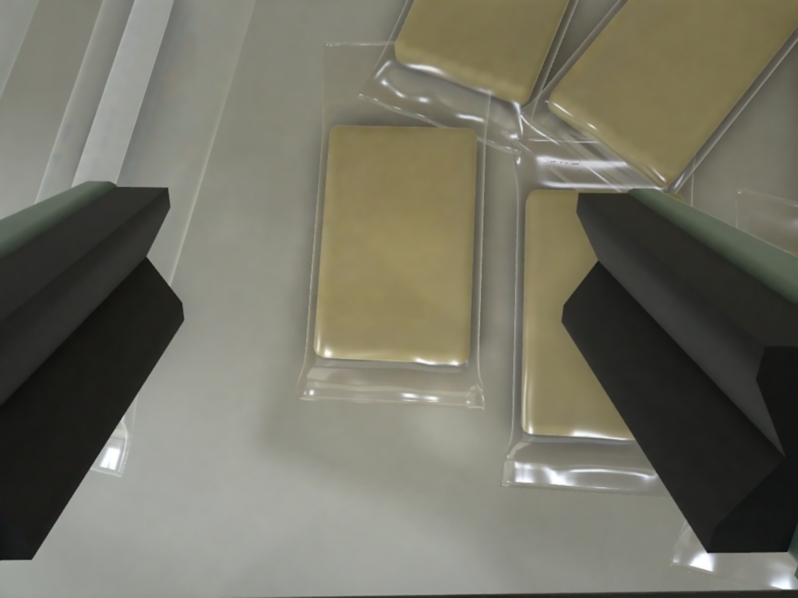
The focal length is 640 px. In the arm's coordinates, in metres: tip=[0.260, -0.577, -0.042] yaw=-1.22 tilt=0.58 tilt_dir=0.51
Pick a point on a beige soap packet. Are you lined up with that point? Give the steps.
Beige soap packet: at (382, 307)
Going straight down, the gripper lands at: (391, 283)
Error right in the image ≈ -0.002 m
Error up in the image ≈ -0.005 m
Image right, in the arm's axes = (cos(yaw), sin(yaw)) = (cos(-1.22), sin(-1.22)) = (0.344, -0.939)
Image up, in the arm's axes = (-sin(yaw), cos(yaw)) = (0.939, 0.344)
Move = error right × image right + error up × image up = -0.002 × (0.344, -0.939) + (-0.005) × (0.939, 0.344) = (-0.005, 0.000) m
Goal = tip + move = (0.260, -0.577) + (-0.005, 0.000) = (0.255, -0.577) m
Distance to move = √((-0.005)² + 0.000²) = 0.005 m
Lined up (within 0.02 m)? 0.005 < 0.02, so yes
